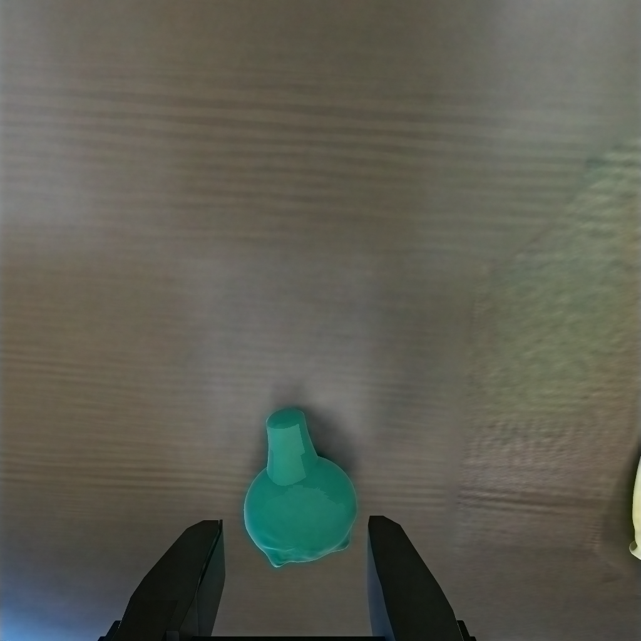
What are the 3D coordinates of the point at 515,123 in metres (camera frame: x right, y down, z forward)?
(0.057, -0.058, 0.101)

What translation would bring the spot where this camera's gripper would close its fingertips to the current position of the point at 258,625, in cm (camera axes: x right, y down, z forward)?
(-2.8, 9.4, 7.1)

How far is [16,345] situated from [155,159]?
3.64 inches

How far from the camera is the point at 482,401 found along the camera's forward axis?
138 mm

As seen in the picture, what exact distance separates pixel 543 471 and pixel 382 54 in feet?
0.562

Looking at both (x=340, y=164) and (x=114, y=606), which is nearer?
(x=340, y=164)

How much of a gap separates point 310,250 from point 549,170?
0.255 ft

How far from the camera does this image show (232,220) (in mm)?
113

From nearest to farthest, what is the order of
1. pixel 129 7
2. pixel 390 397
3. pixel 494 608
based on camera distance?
pixel 129 7
pixel 390 397
pixel 494 608

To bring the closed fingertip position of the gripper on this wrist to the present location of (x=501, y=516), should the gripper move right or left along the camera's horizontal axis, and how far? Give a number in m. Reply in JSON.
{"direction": "right", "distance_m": 0.094}

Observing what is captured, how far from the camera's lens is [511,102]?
0.099 meters

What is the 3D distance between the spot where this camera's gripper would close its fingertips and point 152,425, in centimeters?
7.6

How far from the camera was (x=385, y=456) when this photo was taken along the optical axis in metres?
0.150

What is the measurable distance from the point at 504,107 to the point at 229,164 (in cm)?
8.3

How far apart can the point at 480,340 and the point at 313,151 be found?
0.290ft

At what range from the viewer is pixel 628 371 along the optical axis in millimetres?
132

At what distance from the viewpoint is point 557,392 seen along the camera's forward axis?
136 mm

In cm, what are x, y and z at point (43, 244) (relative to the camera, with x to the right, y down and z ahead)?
(-9.5, -2.6, 11.7)

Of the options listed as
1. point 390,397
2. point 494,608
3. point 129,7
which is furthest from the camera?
point 494,608

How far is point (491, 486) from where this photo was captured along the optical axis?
0.155m

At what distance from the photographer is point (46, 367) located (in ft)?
0.445

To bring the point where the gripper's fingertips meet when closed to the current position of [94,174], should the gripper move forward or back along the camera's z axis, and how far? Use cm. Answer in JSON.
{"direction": "back", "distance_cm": 2.0}

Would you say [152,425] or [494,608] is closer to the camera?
[152,425]

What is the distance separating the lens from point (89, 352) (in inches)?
5.23

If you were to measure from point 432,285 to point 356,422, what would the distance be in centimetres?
6.4

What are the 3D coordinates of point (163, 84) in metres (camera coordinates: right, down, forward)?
(-0.045, -0.068, 0.099)
